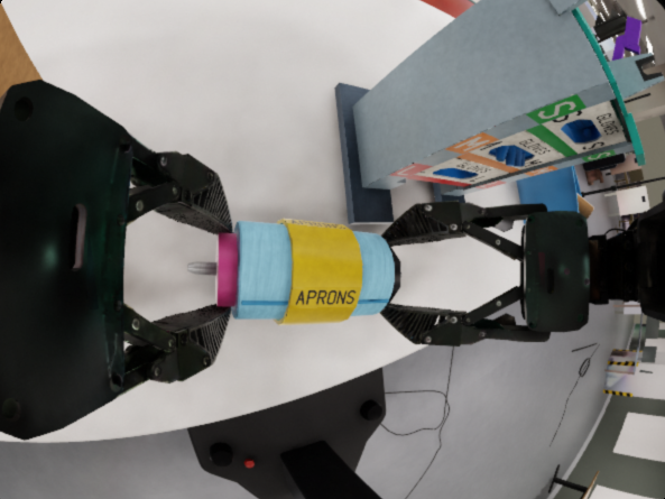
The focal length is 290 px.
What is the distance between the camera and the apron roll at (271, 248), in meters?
I'd estimate 0.170 meters.
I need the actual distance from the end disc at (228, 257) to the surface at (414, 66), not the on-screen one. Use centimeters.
Best guess: 20.0 centimeters.
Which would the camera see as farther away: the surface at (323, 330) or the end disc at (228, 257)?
The surface at (323, 330), it's more distant.
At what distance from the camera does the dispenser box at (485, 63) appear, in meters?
About 0.134 meters from the camera.
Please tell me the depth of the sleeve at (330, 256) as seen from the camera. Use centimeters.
It's 18.0 centimeters away.
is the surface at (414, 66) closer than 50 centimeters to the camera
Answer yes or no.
Yes.
